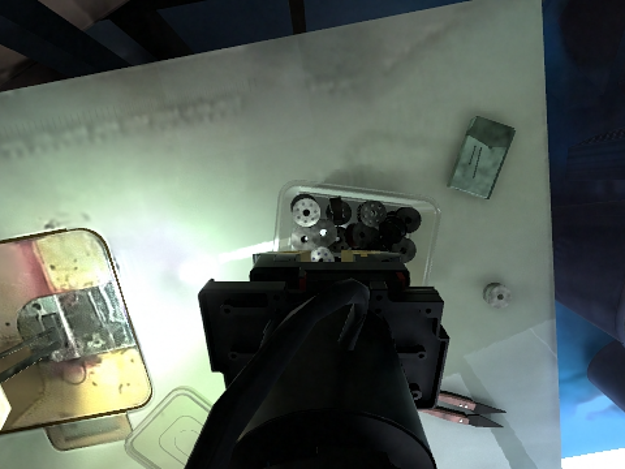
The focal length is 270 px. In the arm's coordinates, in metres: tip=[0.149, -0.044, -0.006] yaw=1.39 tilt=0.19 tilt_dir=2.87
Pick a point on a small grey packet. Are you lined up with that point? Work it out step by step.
Small grey packet: pixel (488, 162)
Going straight down, the gripper lands at: (325, 256)
Error right in the picture ≈ 0.134 m
Error up in the picture ≈ 0.075 m
Picture right, in the arm's axes = (cos(yaw), sin(yaw)) = (cos(1.39), sin(1.39)) = (0.180, 0.984)
Picture up, in the arm's axes = (-sin(yaw), cos(yaw)) = (-0.984, 0.180)
Move = error right × picture right + error up × picture up = 0.134 × (0.180, 0.984) + 0.075 × (-0.984, 0.180) = (-0.050, 0.145) m
Target = tip + move = (0.149, -0.044) + (-0.050, 0.145) = (0.099, 0.101) m
Distance to move = √((-0.050)² + 0.145²) = 0.153 m
Lined up (within 0.02 m)? 0.153 ≥ 0.02, so no
